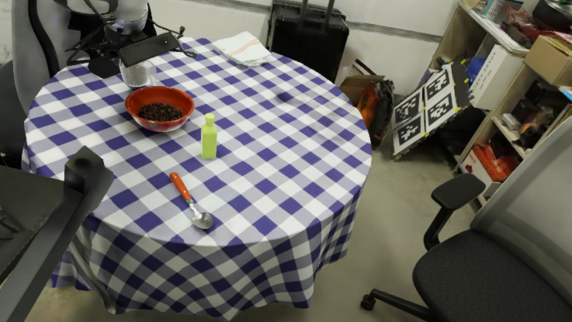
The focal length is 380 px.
camera distance: the green bottle near (210, 129) less than the red bowl near (178, 99)? -> yes
camera distance: the spoon near (206, 219) less than the surface at (456, 203)? -> yes
camera distance: the surface at (3, 243) less than the surface at (571, 271)? -> yes
